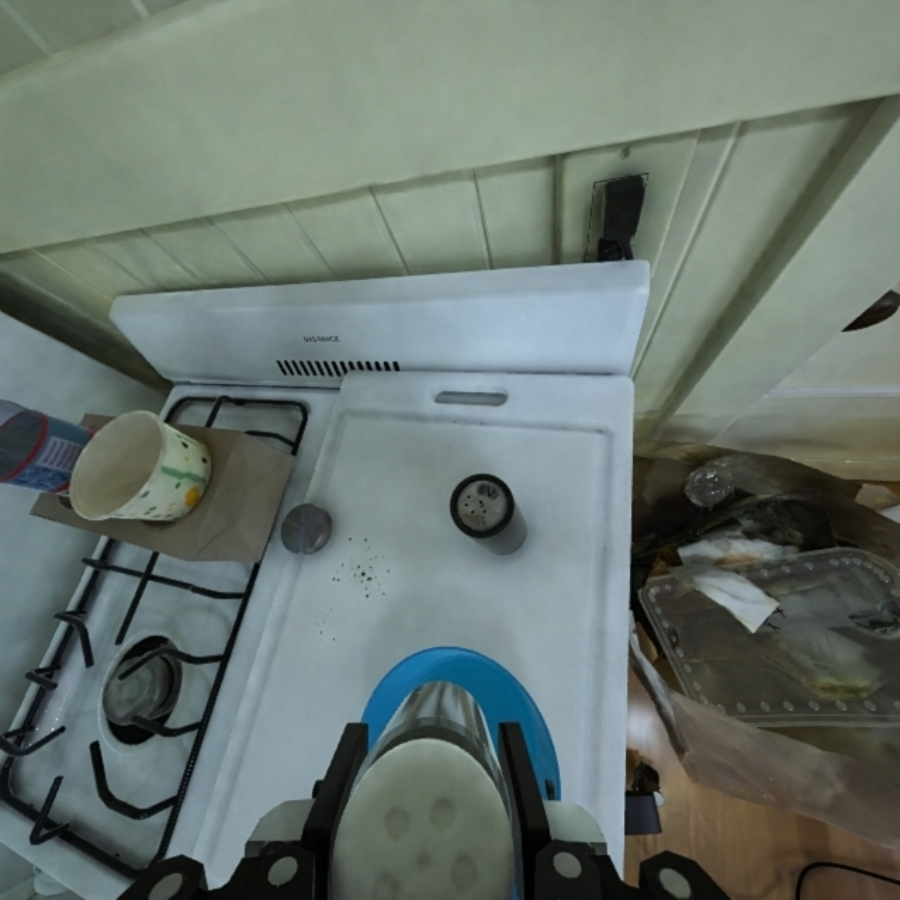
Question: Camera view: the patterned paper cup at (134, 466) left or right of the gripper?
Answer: left

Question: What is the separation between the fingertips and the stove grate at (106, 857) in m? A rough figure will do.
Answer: 0.44

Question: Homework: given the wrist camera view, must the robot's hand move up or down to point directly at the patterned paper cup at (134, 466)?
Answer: up

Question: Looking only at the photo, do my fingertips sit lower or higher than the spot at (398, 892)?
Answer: higher

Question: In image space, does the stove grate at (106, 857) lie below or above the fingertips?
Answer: below

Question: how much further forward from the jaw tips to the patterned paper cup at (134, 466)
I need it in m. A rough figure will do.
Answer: 0.19

